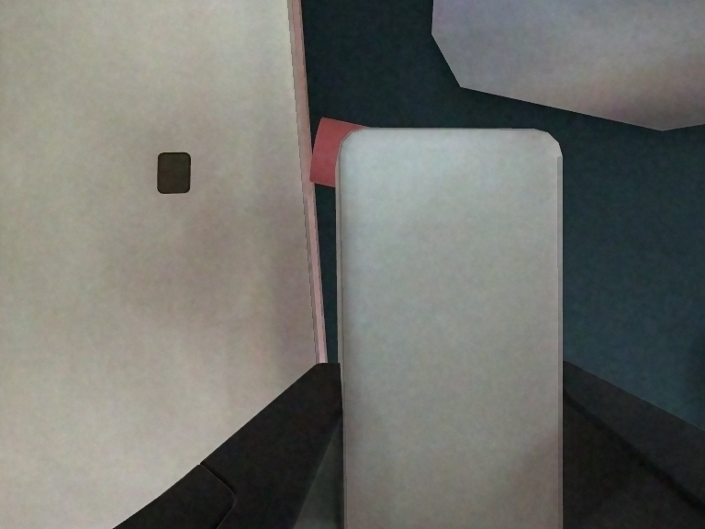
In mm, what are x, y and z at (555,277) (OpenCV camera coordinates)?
(21, 1, 86)

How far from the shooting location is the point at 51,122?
0.142 m

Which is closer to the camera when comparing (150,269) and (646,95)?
(150,269)

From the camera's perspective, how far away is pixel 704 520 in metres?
0.064

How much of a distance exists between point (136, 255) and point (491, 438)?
0.080 meters

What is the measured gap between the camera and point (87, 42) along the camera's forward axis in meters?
0.141

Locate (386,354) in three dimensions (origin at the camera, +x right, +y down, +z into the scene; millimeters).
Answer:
(3, 9, 87)

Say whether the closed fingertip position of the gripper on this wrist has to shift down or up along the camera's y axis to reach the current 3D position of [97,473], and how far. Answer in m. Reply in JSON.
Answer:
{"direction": "down", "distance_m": 0.019}

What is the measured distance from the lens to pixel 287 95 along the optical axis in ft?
0.465

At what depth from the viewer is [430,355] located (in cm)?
8.7

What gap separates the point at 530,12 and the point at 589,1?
0.019m

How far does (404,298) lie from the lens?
0.086 meters

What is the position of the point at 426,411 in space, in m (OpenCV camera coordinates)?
(0.008, 0.015, 0.087)

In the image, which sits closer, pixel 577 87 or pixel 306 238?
pixel 306 238

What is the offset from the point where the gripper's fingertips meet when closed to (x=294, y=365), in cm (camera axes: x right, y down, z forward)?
(-1.9, 0.0, 3.7)

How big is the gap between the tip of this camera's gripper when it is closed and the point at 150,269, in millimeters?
59

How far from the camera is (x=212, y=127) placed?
142mm

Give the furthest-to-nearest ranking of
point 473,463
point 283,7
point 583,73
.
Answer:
point 583,73 > point 283,7 > point 473,463

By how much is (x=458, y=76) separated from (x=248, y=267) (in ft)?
0.415

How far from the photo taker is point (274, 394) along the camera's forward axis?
146mm

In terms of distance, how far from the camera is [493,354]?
0.087m

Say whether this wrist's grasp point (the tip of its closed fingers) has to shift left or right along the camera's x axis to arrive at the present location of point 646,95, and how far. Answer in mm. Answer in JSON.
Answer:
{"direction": "right", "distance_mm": 69}

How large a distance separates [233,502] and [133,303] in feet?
0.276

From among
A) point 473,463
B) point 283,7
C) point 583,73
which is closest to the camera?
point 473,463

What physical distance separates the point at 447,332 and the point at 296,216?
0.204 ft

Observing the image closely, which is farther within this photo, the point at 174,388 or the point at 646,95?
the point at 646,95
